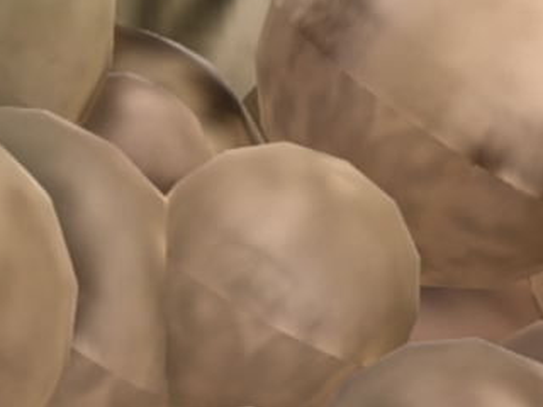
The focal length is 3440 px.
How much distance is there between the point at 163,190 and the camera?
397 millimetres

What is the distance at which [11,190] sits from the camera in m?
0.333

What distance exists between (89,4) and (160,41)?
0.067 meters

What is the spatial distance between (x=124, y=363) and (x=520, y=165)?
59mm

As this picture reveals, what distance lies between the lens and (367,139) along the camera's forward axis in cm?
40.0

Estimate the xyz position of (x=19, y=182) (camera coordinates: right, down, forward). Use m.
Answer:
(-0.025, -0.002, 0.337)

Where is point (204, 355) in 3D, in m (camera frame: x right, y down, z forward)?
(-0.007, 0.016, 0.363)

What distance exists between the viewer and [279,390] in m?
0.363

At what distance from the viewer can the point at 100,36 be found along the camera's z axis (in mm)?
388

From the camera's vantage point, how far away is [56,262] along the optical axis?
336 mm

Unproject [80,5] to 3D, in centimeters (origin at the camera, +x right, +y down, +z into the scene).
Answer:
(-2.1, -2.2, 38.3)

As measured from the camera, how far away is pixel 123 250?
0.363m

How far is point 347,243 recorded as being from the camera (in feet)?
1.197

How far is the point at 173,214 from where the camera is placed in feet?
1.218
